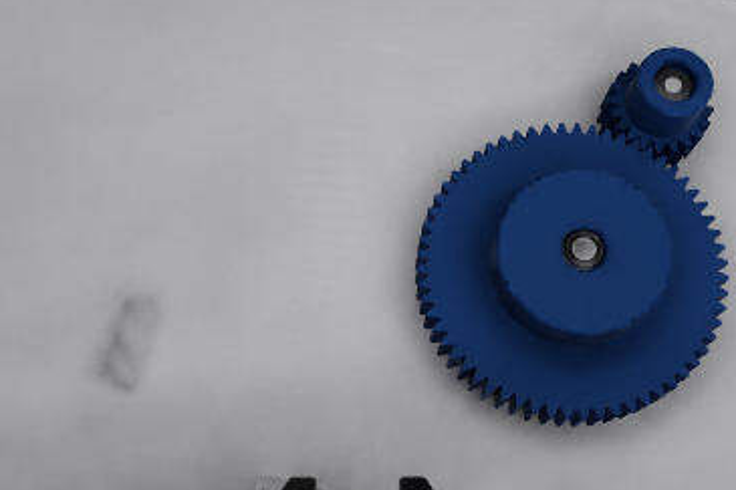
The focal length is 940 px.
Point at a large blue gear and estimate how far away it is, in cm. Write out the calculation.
Position in the image: (640, 331)
Endpoints: (415, 275), (727, 275)
Size in pixels = 727 - 415 = 312 px
Physical size ~ 6.2 cm
Distance = focal length * physical size / size in pixels = 940 * 6.2 / 312 = 18.7 cm
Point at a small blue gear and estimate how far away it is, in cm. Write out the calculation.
Position in the image: (632, 99)
Endpoints: (639, 149), (685, 50)
Size in pixels = sqrt((685 - 639)**2 + (149 - 50)**2) = 109 px
Physical size ~ 2.1 cm
Distance = focal length * physical size / size in pixels = 940 * 2.1 / 109 = 18.1 cm
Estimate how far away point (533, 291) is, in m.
0.175
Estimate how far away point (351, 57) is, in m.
0.210
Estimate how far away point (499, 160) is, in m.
0.193
